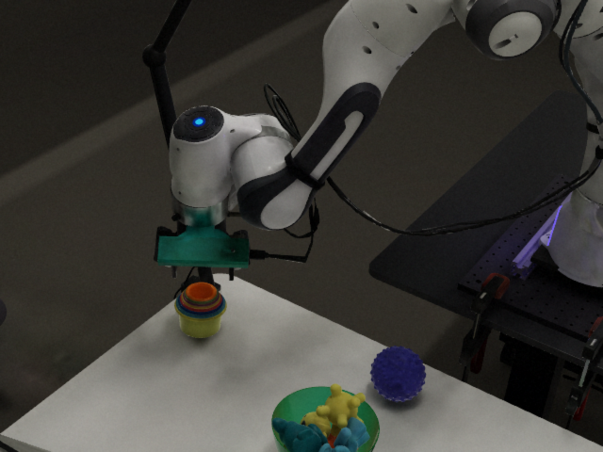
Q1. Please tell me the depth of the yellow-green stacking cup seen at (x=190, y=325) as seen from the camera.
A1. Roughly 1.67 m

Q2. distance camera the orange stacking cup seen at (x=192, y=292)
A2. Roughly 1.69 m

Q3. Distance from camera to the light blue toy seen at (x=347, y=438): does it exceed 3.1 m?
A3. No

Q4. What is the depth value of the purple ball seen at (x=391, y=363)?
A4. Roughly 1.55 m

